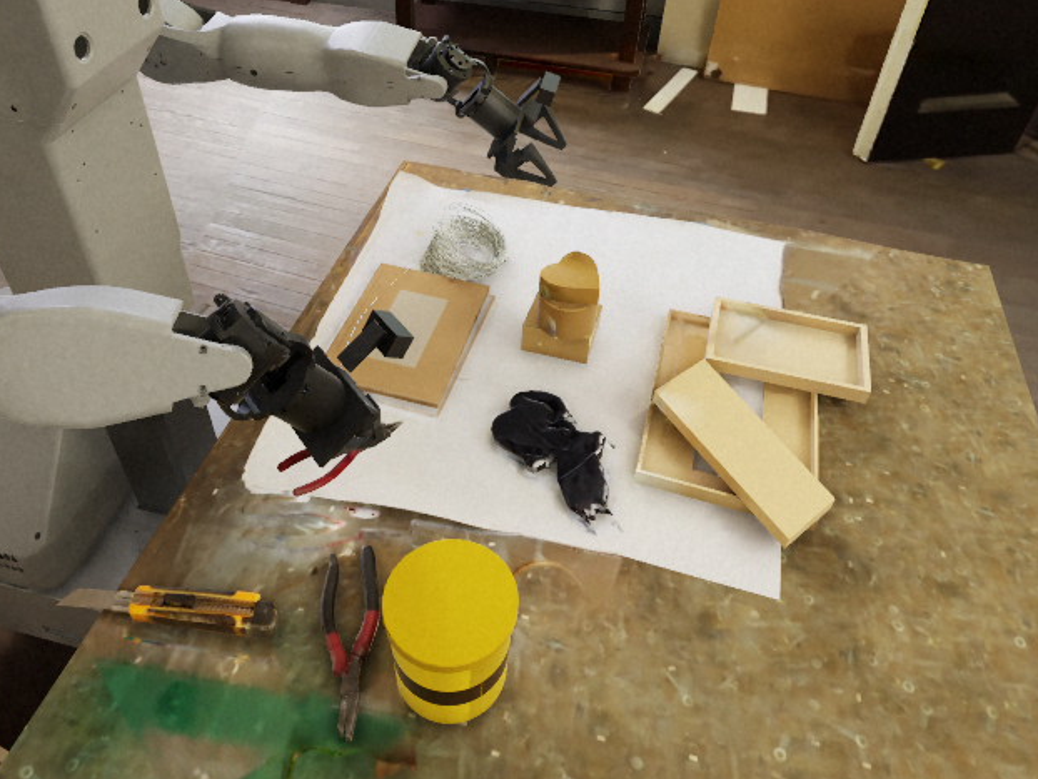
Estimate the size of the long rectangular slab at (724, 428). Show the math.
True size ≈ 23.1 cm
Edge pixels: (677, 375), (810, 525)
Size in pixels = √((810 - 677)² + (525 - 375)²) = 200 px
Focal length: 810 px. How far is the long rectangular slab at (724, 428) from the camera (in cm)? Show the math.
Depth = focal length · true size / size in pixels = 810 · 23.1 / 200 = 93.6 cm
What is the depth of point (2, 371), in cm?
56.6
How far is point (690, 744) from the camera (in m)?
0.731
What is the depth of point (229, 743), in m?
0.723
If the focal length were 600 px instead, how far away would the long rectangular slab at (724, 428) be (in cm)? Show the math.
Depth = focal length · true size / size in pixels = 600 · 23.1 / 200 = 69.3 cm
